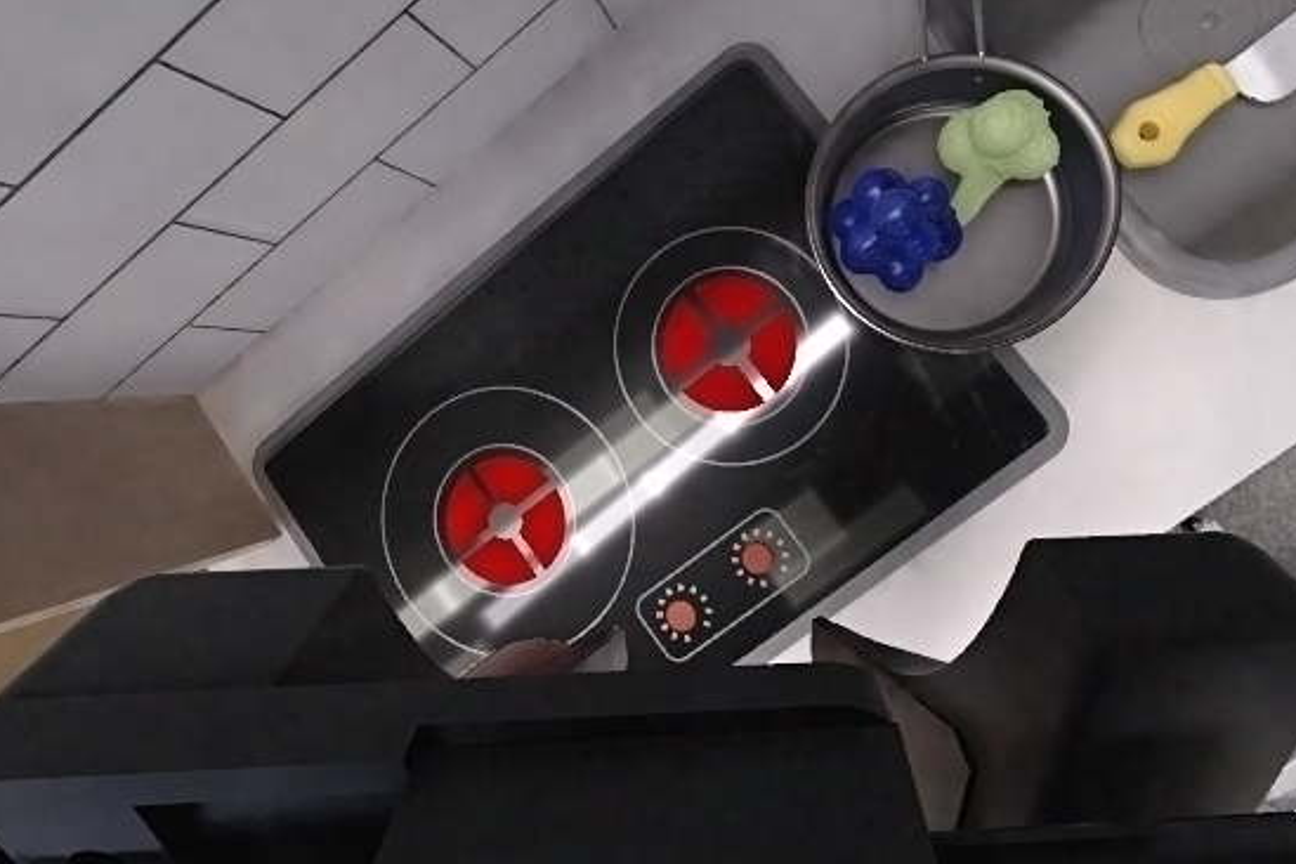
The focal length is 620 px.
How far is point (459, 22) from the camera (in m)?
0.200
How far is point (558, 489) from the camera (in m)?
0.245
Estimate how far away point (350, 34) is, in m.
0.180
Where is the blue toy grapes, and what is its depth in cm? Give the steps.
Position in the image: (879, 208)
Opposite edges: (844, 266), (946, 182)
Size in pixels = √((946 - 844)² + (266 - 182)²) = 132 px
Physical size ≈ 4.3 cm
Depth = focal length × physical size / size in pixels = 620 × 4.3 / 132 = 20.2 cm
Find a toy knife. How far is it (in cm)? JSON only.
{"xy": [1278, 67], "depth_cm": 27.0}
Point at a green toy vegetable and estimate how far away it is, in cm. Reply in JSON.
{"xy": [978, 142], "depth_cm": 20.0}
